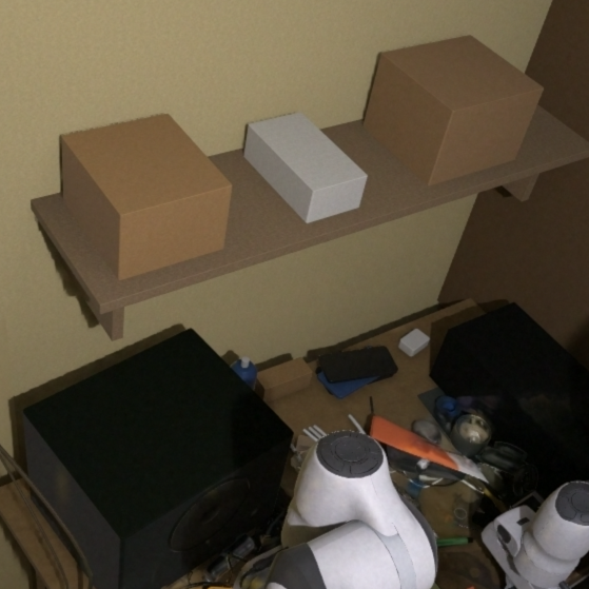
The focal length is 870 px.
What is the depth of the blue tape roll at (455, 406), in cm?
167.3
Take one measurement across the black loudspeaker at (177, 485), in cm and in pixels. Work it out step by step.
Real size ≈ 35.4 cm
Edges: (101, 371), (221, 550)
Size in pixels = √((221 - 101)² + (550 - 371)²) = 216 px
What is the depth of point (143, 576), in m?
1.296
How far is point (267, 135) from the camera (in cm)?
131.4
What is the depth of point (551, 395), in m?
1.622
